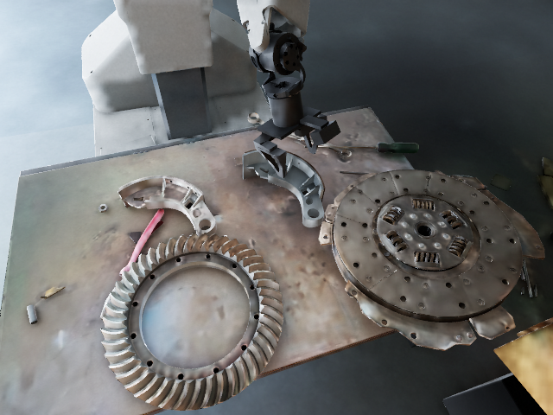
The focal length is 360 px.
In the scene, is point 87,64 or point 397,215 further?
point 87,64

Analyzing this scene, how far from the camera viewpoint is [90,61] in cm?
96.9

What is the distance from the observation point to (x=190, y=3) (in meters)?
0.706

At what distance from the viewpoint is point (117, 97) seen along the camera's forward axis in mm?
999

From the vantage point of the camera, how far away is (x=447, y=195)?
66.6 cm

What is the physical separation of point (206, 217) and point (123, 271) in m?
0.170

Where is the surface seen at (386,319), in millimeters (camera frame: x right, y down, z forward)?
(165, 168, 538)

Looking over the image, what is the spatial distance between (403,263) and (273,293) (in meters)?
0.222

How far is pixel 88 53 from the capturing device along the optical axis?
0.997 meters

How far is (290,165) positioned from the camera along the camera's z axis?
724 millimetres

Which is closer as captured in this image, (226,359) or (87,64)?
(226,359)

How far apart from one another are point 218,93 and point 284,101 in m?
0.553

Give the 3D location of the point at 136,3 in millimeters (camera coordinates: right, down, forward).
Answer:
(-264, -385, 679)

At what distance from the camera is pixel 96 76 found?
940 mm

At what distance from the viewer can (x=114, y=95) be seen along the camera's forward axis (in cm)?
99.2

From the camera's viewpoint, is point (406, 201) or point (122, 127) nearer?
point (406, 201)

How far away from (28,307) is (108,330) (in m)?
0.154

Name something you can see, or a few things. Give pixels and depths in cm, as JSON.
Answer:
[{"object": "red handled pliers", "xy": [158, 223], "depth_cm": 68.5}, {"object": "clutch plate", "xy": [430, 265], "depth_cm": 56.9}, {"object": "grey brake shoe", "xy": [179, 190], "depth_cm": 69.5}, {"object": "metal ring gear", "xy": [231, 375], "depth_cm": 50.7}]
